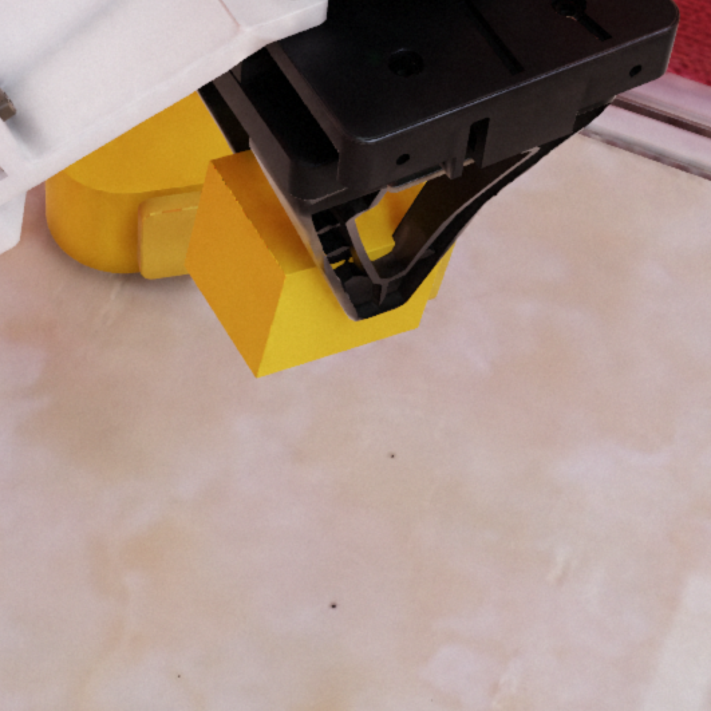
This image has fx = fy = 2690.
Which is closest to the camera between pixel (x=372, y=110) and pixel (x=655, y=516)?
pixel (x=372, y=110)

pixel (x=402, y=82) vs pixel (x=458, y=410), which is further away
pixel (x=458, y=410)

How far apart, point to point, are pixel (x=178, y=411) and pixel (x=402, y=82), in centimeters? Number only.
21.4

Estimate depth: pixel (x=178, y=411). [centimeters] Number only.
63.5

